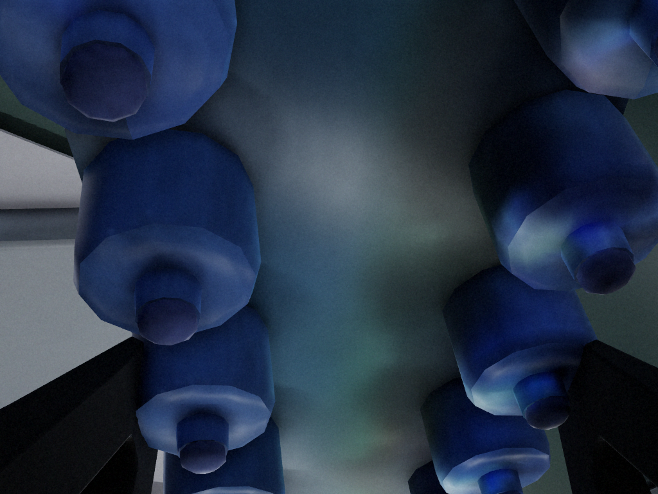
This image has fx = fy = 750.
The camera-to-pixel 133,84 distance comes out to 2.1 in.
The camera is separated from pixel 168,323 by 2.8 in.
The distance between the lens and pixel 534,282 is 3.3 in.
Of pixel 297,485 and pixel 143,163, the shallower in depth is pixel 143,163.
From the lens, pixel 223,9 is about 2.2 in away.
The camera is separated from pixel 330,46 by 3.0 in.
